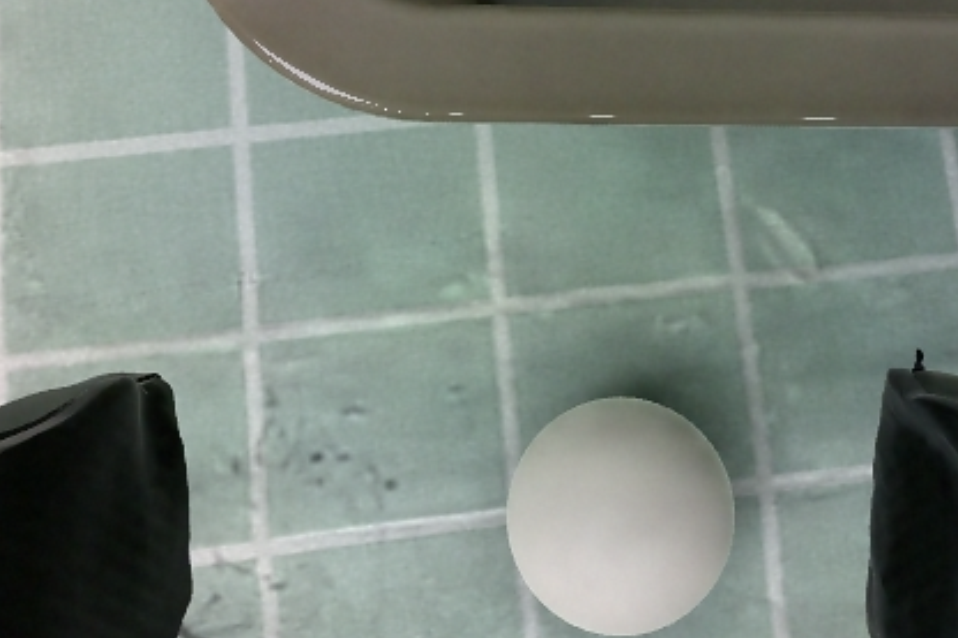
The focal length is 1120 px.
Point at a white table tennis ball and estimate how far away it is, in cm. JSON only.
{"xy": [618, 540], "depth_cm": 17.8}
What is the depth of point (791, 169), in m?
0.229
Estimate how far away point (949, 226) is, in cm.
22.9
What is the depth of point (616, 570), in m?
0.178
